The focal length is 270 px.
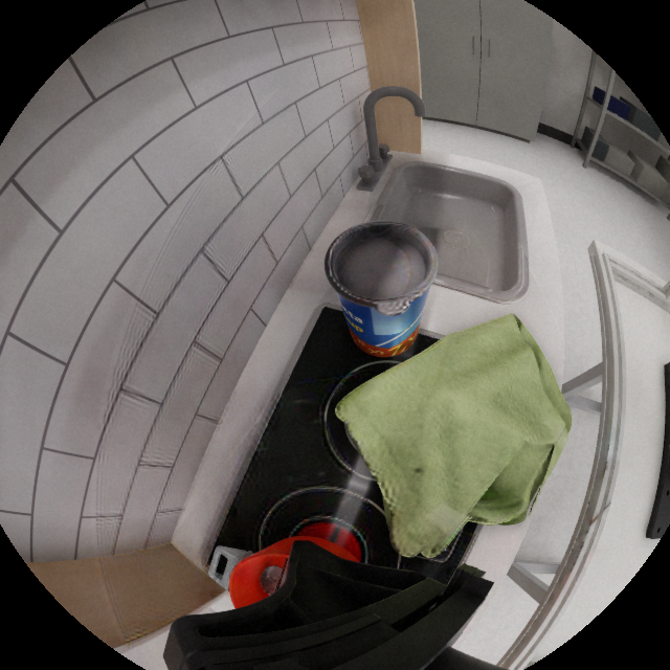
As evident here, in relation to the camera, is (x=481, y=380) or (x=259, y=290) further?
(x=259, y=290)

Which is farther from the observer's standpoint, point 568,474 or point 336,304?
point 568,474

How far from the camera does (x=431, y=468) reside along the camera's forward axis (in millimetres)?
149

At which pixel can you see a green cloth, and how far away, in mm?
[416,420], 168 mm

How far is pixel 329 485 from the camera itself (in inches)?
6.68

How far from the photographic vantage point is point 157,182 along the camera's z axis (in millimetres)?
101

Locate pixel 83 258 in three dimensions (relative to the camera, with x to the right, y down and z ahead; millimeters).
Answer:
(-115, -35, 78)

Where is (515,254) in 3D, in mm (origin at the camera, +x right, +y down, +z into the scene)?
(198, -88, 235)

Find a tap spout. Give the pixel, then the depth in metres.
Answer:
[414,96], 0.207 metres

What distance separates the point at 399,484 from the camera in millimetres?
155

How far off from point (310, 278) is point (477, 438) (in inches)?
8.11

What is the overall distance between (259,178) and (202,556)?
317mm

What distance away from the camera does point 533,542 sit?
42.4 centimetres

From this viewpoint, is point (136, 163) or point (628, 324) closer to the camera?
point (136, 163)

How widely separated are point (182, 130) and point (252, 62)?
81 mm

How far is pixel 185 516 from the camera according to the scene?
17.7 centimetres

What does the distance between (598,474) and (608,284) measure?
19.6 cm

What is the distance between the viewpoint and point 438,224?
0.321m

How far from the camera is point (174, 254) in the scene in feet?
0.426
